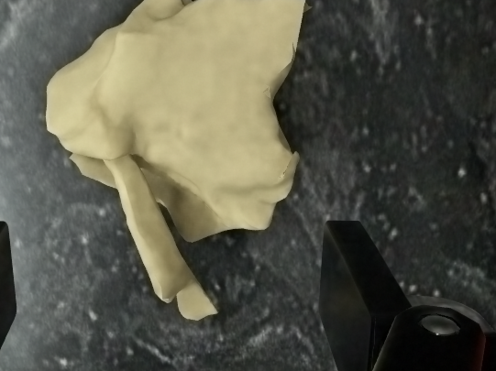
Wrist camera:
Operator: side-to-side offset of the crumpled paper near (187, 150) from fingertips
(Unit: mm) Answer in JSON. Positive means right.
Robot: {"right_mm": 4}
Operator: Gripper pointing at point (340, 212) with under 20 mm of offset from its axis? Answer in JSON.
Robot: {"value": false}
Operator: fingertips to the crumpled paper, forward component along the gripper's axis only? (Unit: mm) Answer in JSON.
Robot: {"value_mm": 35}
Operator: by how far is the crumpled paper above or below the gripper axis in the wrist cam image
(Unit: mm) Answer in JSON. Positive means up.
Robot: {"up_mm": 12}
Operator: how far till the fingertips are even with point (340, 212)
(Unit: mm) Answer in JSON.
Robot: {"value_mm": 71}
